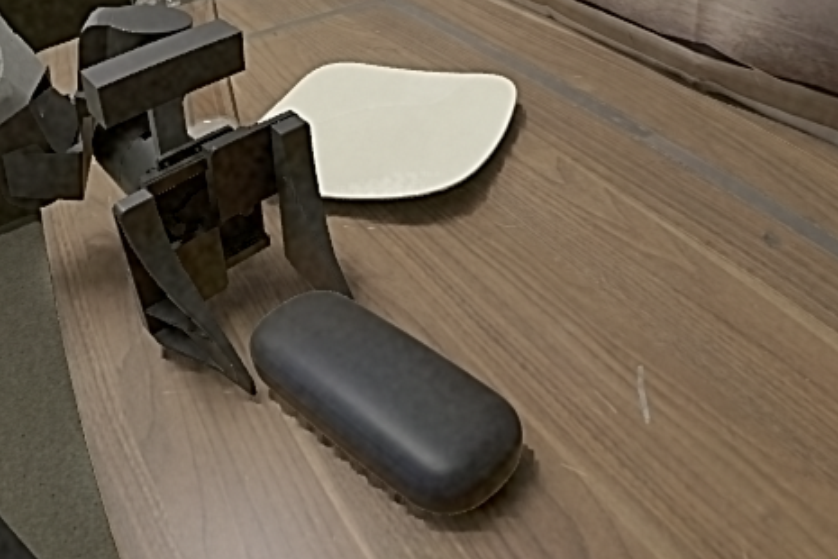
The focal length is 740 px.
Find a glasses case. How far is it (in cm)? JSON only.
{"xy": [451, 421], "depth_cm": 32.5}
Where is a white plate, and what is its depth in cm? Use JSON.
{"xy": [406, 139], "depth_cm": 59.6}
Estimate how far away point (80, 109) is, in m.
0.400
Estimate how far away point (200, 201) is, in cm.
40.6
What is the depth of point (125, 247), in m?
0.354
